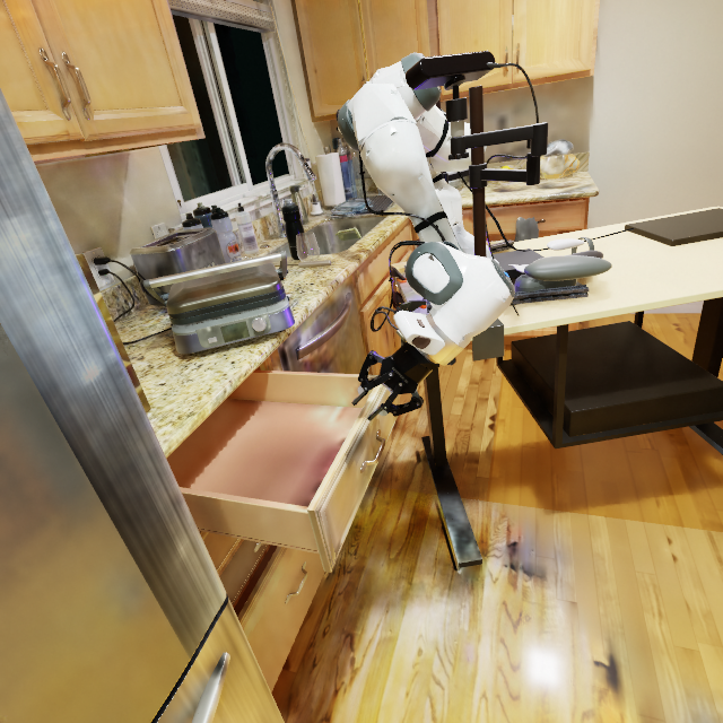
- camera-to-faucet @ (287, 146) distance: 1.97m
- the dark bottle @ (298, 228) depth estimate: 1.73m
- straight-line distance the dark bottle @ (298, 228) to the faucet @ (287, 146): 0.50m
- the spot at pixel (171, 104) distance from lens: 1.24m
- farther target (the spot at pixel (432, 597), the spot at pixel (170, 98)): The spot at pixel (432, 597)
